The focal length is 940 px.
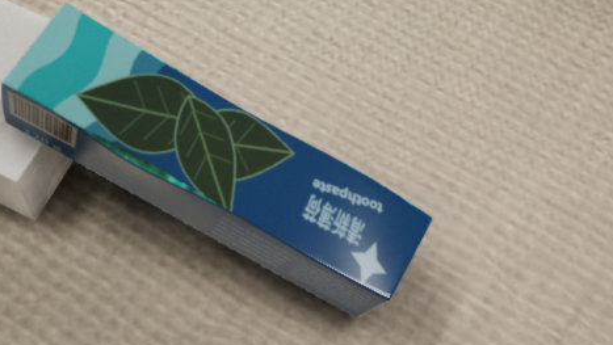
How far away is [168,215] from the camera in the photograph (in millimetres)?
497

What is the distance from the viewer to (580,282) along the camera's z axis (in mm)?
489

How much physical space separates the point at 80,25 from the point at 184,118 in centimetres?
6.7

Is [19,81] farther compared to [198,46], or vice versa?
[198,46]

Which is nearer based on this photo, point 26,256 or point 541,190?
point 26,256

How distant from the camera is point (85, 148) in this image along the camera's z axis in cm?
44.7

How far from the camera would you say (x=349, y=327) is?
1.544 ft

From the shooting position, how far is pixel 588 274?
0.491 metres

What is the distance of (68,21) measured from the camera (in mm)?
446

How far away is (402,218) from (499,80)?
0.142 metres

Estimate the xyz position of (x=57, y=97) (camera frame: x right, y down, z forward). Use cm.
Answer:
(-11.4, -3.4, 43.0)

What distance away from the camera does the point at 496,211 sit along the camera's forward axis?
19.98 inches

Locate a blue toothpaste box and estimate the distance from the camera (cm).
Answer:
(319, 223), 43.8 cm

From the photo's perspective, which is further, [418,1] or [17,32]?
[418,1]

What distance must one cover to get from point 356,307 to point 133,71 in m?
0.156

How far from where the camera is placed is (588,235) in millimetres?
503

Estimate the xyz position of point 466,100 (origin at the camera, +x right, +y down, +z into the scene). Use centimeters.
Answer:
(9.2, -4.1, 54.3)

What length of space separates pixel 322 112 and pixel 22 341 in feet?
0.667
